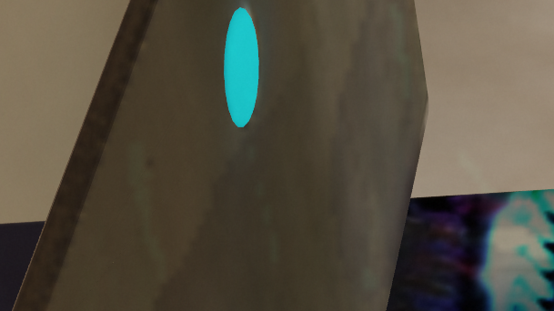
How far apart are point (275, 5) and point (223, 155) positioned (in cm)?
6.9

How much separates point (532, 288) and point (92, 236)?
0.338 metres

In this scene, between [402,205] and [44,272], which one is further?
[402,205]

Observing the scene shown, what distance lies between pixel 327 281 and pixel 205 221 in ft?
0.465

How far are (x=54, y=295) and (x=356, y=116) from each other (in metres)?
0.290

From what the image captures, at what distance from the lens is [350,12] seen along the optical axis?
2.114 ft

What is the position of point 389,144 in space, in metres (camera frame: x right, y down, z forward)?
(0.044, -0.004, 0.711)

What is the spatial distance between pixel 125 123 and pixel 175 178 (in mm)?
40

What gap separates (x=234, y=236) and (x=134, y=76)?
0.311 feet

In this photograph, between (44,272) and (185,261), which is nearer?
(44,272)

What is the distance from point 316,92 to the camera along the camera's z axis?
598mm

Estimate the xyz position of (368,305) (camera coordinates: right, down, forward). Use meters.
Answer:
(0.034, 0.055, 0.678)

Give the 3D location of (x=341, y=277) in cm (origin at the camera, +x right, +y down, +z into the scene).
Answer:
(2.2, 4.2, 63.5)

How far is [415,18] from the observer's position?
29.91 inches

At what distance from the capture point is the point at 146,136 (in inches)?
17.11

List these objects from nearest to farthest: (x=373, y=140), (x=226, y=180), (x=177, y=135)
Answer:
(x=177, y=135)
(x=226, y=180)
(x=373, y=140)

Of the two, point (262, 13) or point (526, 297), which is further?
point (526, 297)

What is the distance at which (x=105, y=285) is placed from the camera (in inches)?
16.06

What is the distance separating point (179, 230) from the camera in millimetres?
460

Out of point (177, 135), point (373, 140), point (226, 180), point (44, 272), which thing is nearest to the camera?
point (44, 272)

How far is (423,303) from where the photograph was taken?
715mm

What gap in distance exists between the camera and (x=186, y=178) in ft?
1.526

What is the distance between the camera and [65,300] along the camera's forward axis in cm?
38.4
